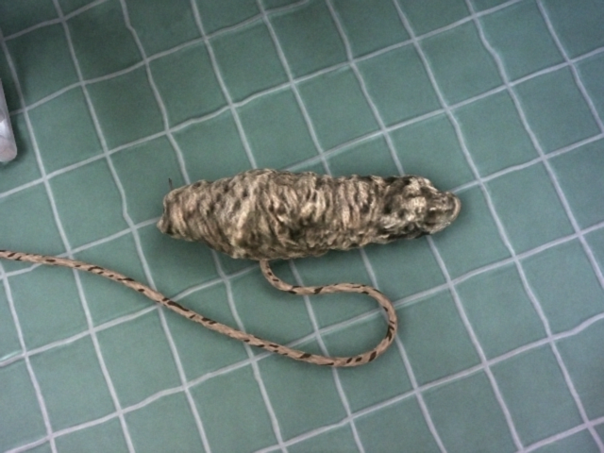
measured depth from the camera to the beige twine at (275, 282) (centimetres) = 39.8
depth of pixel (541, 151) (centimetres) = 41.7
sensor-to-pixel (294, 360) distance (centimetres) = 40.0
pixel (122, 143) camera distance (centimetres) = 42.8
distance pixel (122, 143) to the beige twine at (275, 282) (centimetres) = 12.1
